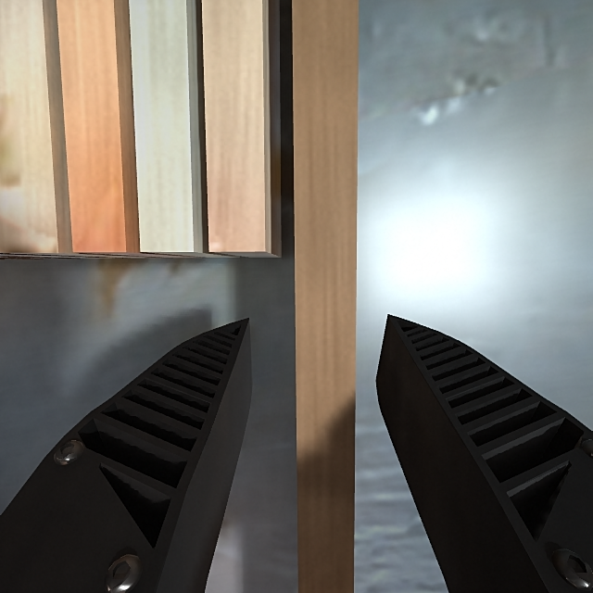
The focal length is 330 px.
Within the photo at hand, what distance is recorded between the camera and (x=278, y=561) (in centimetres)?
15.1

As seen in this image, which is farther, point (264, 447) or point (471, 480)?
point (264, 447)

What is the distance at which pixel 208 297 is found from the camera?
5.47 inches

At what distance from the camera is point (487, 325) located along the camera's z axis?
0.140 meters

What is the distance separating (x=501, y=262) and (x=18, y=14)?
6.61 inches

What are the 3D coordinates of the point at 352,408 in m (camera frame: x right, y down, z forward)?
(0.014, 0.027, 0.079)

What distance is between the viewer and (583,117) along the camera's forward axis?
13.2 centimetres

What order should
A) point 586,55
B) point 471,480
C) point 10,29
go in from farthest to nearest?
1. point 586,55
2. point 10,29
3. point 471,480

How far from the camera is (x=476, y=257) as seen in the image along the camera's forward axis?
5.41 inches

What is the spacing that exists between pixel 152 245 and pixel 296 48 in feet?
0.176

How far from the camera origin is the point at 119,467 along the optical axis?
0.158 ft

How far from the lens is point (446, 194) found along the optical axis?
0.135m

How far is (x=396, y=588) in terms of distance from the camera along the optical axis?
6.00 inches

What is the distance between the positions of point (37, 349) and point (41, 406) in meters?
0.025

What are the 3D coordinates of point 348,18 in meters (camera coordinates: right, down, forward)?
(0.011, -0.060, 0.070)

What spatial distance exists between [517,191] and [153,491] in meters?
0.159

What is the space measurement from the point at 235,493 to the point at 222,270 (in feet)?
0.331

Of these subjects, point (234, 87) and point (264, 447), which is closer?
point (234, 87)

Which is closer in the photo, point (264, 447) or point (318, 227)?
point (318, 227)

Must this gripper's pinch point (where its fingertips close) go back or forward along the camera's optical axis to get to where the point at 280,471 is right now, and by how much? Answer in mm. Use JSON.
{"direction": "forward", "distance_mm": 53}

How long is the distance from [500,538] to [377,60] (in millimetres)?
153

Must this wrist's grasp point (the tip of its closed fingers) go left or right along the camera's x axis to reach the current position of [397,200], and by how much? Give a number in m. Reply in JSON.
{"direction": "right", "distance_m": 0.037}

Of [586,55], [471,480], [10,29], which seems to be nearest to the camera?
[471,480]

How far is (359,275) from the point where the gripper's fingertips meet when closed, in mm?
55

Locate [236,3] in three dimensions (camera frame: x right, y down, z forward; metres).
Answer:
(-0.013, -0.063, 0.070)

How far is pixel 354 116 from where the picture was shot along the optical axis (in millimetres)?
72

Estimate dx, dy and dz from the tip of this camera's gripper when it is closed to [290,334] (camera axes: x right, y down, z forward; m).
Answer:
(-0.008, 0.000, 0.047)
